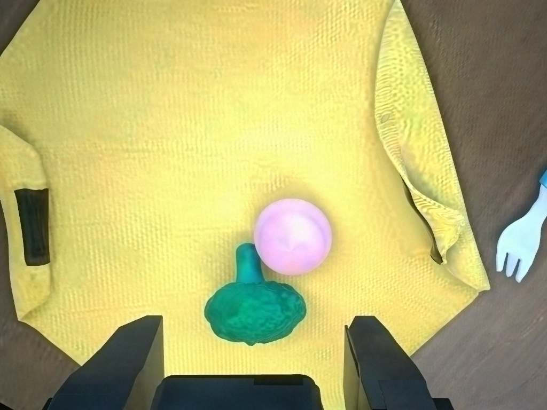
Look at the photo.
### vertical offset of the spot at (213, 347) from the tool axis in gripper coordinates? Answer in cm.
down 10.2 cm

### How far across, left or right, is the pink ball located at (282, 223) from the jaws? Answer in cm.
right 1.1 cm

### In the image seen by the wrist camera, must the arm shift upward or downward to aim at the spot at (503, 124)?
up

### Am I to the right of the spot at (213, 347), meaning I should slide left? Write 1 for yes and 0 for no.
1

